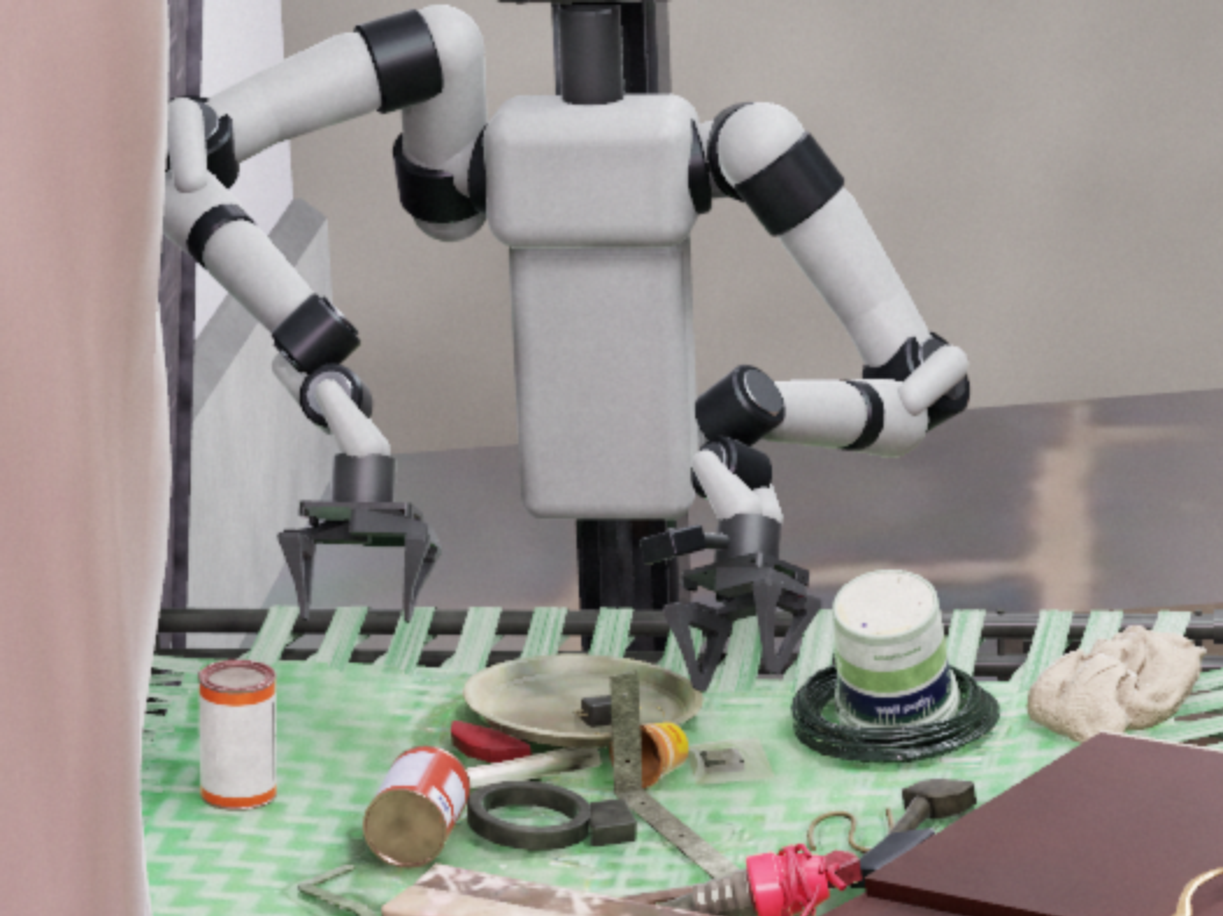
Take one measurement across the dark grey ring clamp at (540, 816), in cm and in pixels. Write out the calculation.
Real size ≈ 14.4 cm
Opposite edges: (467, 816), (631, 816)
Apparent size = 631 − 467 = 164 px
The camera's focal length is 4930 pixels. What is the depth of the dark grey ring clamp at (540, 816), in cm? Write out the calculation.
Depth = focal length × real size / apparent size = 4930 × 14.4 / 164 = 432.9 cm
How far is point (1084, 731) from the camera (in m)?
4.439
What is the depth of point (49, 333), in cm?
238.3
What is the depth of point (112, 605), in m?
2.457
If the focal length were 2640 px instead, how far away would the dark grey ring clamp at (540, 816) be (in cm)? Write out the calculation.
Depth = focal length × real size / apparent size = 2640 × 14.4 / 164 = 231.8 cm
